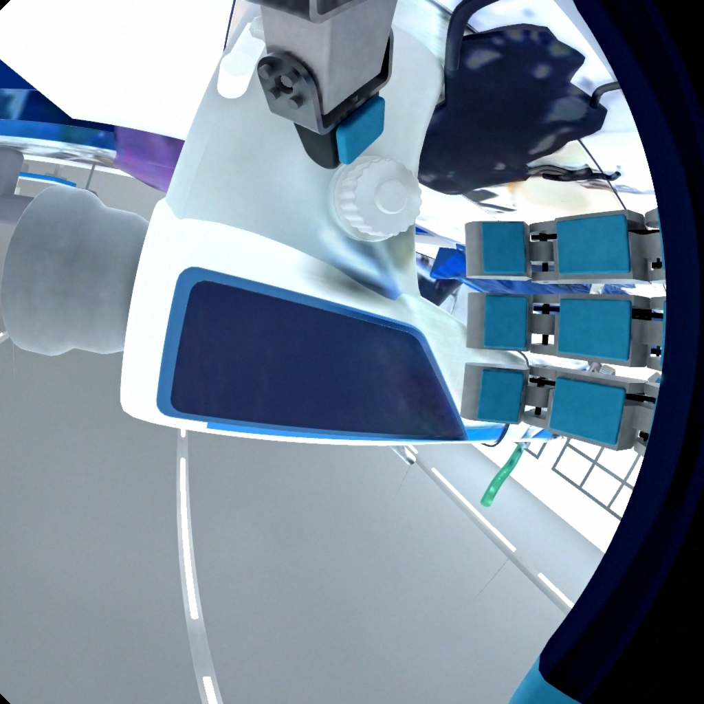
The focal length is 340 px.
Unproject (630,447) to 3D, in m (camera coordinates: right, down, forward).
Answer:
(0.108, 0.037, 0.097)

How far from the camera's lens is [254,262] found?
0.13 meters

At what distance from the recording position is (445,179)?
255 mm

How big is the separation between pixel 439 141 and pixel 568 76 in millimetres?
114

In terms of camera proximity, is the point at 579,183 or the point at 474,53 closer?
the point at 474,53

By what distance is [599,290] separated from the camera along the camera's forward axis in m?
0.34

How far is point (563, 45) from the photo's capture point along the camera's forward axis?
7.2cm

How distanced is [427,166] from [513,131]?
97 millimetres

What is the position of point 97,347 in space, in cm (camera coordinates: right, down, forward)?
(-12.5, -0.2, 13.4)

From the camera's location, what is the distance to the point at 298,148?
0.384 ft

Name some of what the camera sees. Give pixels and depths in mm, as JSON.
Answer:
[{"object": "white dial", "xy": [374, 198], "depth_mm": 119}, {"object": "black string", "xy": [575, 176], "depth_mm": 166}, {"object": "reverse lever", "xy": [240, 75], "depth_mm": 81}]

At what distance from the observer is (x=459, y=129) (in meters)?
0.17

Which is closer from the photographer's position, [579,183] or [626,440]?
[626,440]

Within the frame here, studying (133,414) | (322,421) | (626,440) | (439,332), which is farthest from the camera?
(439,332)

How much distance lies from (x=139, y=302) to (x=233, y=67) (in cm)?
9.4

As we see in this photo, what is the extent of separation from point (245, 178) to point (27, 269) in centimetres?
10.3

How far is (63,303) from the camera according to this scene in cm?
11.1

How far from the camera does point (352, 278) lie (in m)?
0.15
